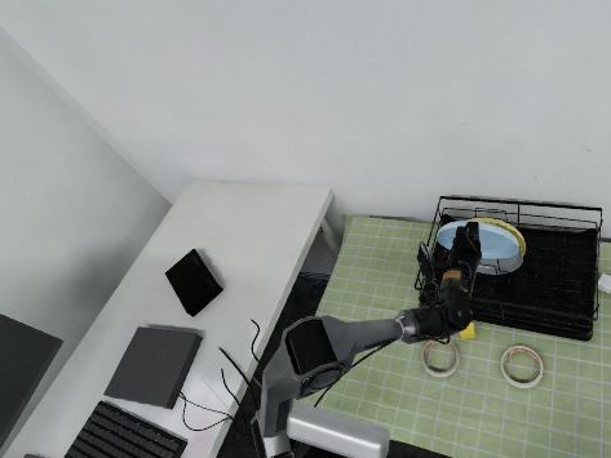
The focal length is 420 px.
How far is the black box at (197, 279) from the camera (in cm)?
119.0
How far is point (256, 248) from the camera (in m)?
1.30
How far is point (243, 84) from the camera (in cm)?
108.9
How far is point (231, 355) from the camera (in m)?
1.11
